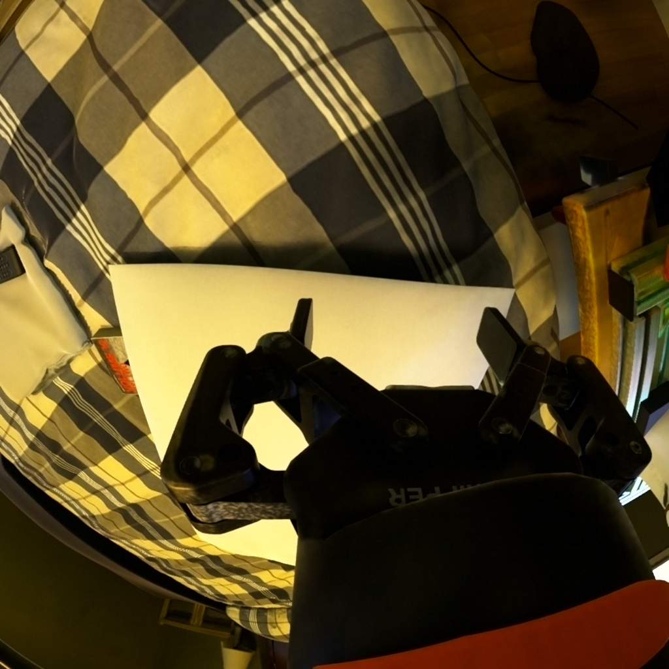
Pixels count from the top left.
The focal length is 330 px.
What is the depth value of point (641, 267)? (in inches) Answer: 7.3 inches
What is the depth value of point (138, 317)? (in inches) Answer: 12.0 inches
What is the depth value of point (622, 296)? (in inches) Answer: 8.0 inches
